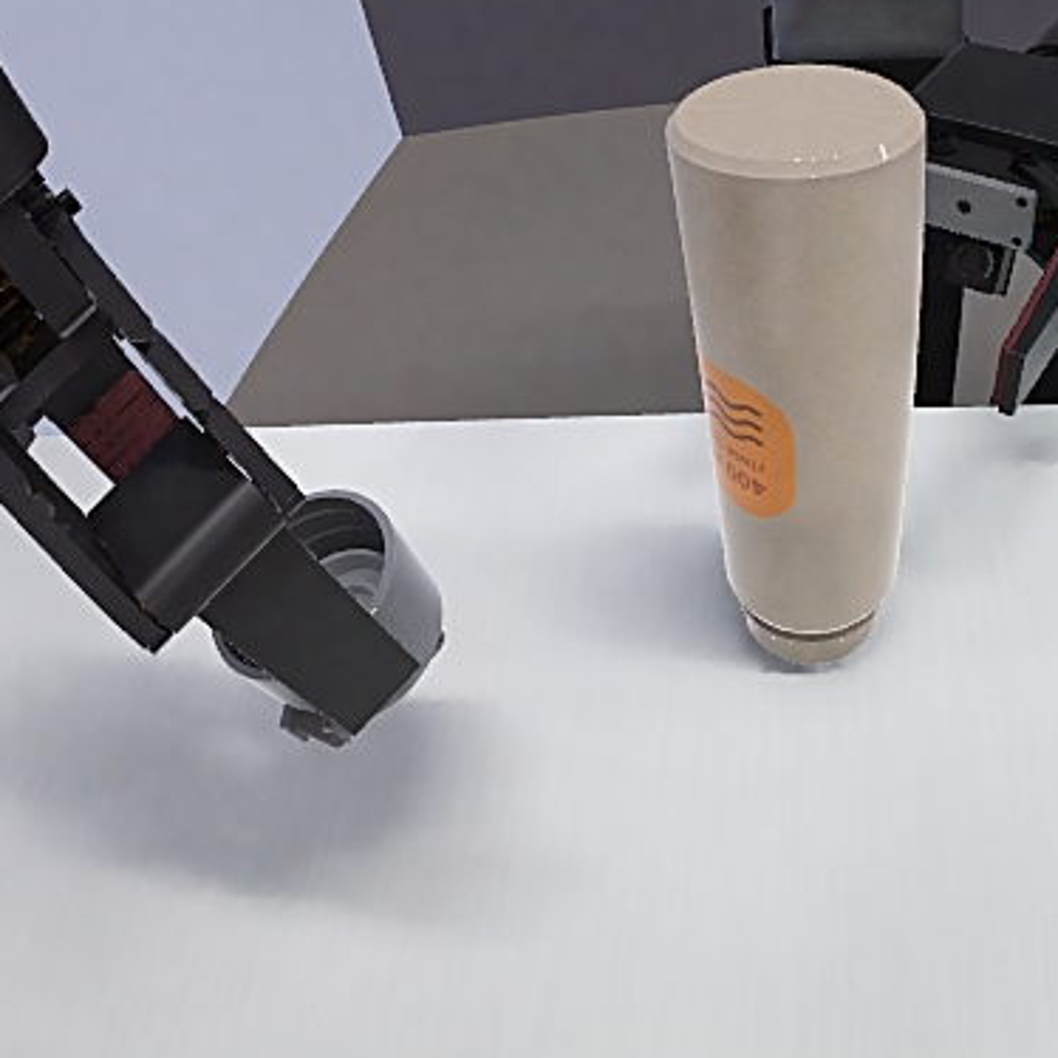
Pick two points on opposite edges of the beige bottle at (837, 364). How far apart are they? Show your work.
True size ≈ 5.3 cm
Edge pixels: (699, 364), (915, 364)
Size in pixels = 915 − 699 = 216 px
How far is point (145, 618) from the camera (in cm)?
11.0
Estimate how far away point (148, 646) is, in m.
0.111
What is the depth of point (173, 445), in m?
0.129
